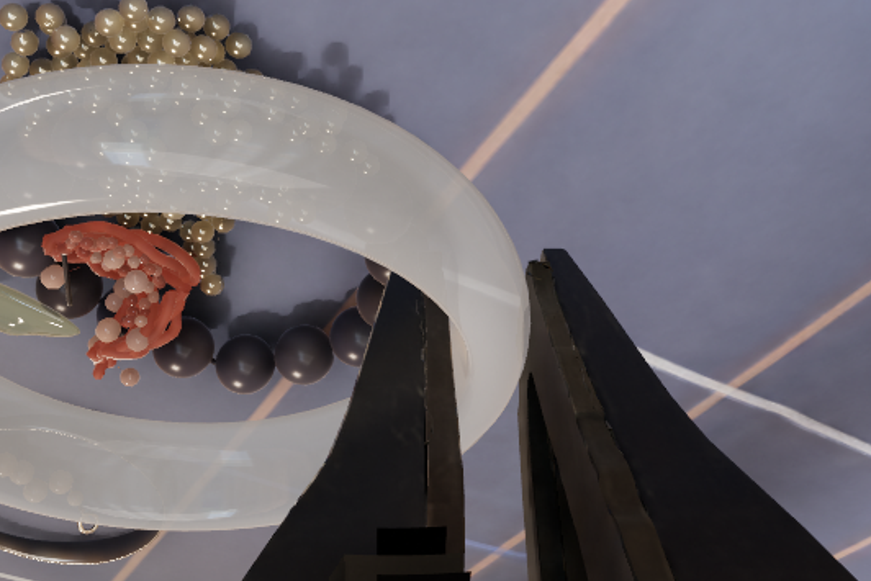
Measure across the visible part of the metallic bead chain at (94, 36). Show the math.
Physical size ≈ 3.6 cm
Endpoints: (11, 41), (229, 30)
Size in the image = √((229 − 11)² + (41 − 30)²) = 218 px
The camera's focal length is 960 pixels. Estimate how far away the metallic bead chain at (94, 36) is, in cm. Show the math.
Distance from the camera = focal length × physical size ÷ size in the image = 960 × 3.6 ÷ 218 = 15.9 cm
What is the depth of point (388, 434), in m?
0.08
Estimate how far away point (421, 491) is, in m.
0.07
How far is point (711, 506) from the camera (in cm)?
6.9
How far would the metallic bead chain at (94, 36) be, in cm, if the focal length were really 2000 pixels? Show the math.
Distance from the camera = focal length × physical size ÷ size in the image = 2000 × 3.6 ÷ 218 = 33.0 cm
